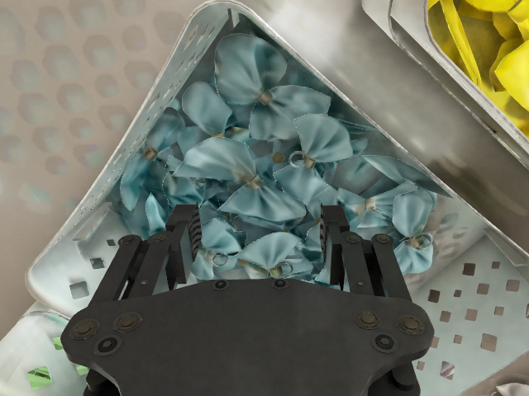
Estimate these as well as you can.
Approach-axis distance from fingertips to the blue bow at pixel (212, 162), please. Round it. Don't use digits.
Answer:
two centimetres
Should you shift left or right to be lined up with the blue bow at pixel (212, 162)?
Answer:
left
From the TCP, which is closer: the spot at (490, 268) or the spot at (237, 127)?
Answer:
the spot at (237, 127)
